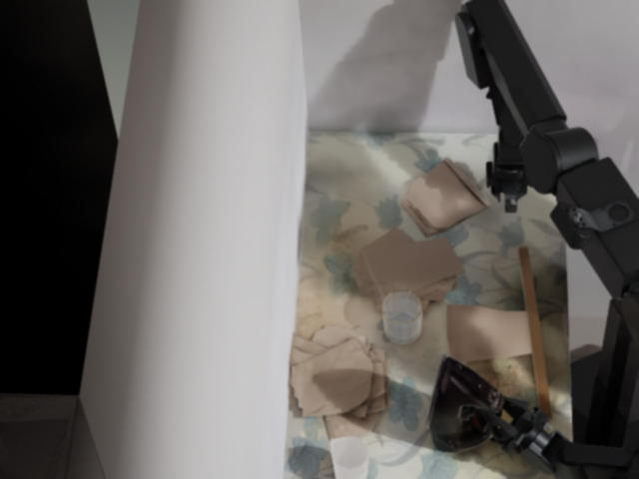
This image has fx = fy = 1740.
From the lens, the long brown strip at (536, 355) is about 12.5 feet away.
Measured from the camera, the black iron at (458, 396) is 11.5 feet away.
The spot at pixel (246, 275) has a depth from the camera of 9.4 feet.
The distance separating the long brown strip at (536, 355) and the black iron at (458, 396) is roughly 1.2 feet.
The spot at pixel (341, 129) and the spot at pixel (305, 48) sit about 1.0 feet from each other.
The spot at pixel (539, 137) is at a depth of 11.3 feet.
